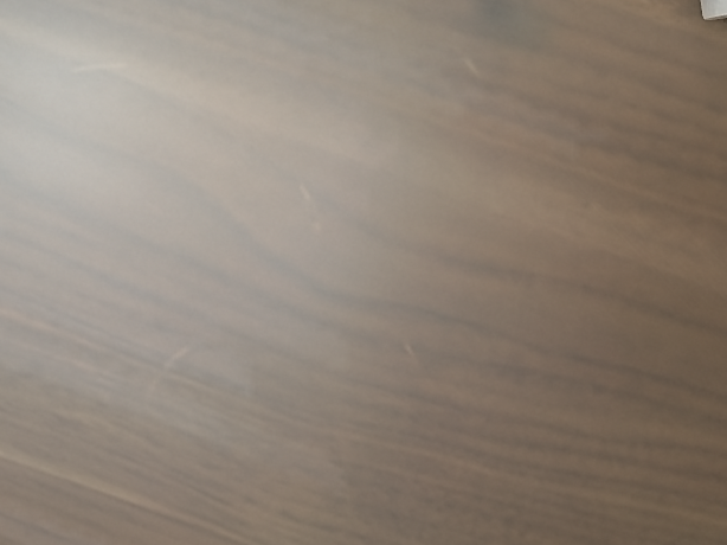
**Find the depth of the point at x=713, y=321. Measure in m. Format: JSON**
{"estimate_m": 0.285}

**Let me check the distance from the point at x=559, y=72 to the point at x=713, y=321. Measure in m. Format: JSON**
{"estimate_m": 0.073}

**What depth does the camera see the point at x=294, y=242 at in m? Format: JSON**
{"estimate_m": 0.295}

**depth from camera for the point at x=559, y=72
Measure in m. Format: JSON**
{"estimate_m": 0.280}

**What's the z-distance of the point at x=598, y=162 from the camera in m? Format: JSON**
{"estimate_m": 0.282}

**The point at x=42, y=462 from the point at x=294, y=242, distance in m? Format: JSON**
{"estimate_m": 0.091}

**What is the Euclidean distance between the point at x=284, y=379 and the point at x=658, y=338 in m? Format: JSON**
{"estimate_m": 0.097}

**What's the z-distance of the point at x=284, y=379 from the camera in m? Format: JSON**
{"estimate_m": 0.302}

